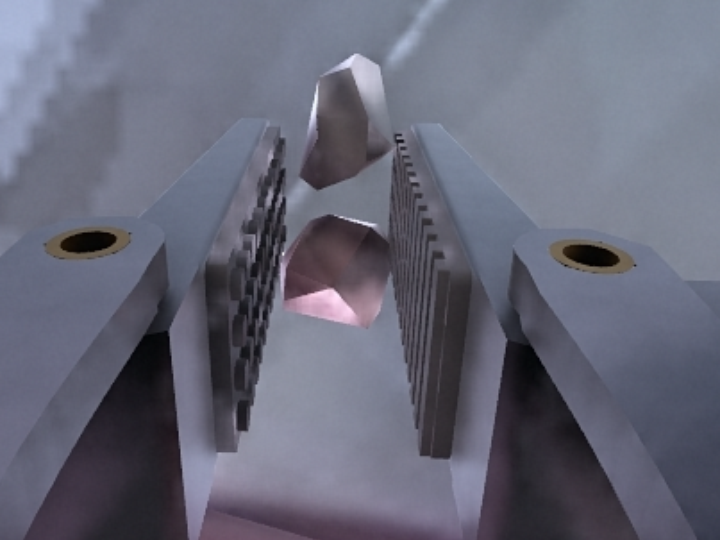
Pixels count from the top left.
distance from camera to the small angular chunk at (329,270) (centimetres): 10.5
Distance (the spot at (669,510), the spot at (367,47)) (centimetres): 13.0
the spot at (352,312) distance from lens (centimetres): 11.2
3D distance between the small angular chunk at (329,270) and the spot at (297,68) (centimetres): 6.0
